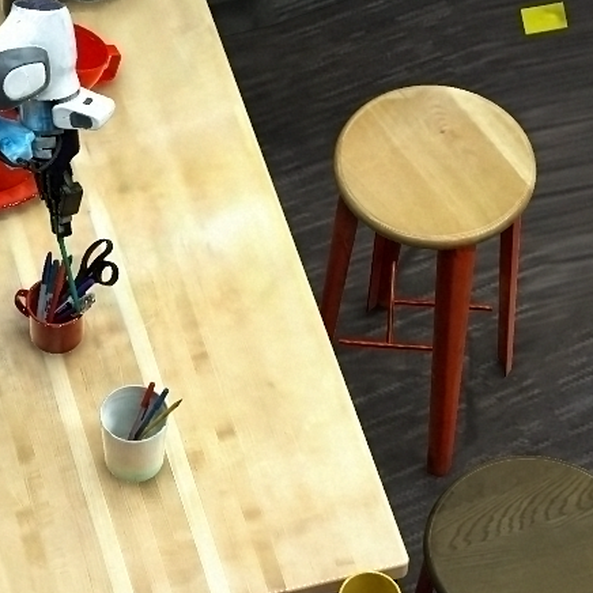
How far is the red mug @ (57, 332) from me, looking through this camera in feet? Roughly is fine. 15 ft or so.
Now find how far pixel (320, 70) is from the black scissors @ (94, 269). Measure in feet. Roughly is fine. Just about 6 ft.
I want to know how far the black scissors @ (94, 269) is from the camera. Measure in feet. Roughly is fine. Somewhere near 15 ft.
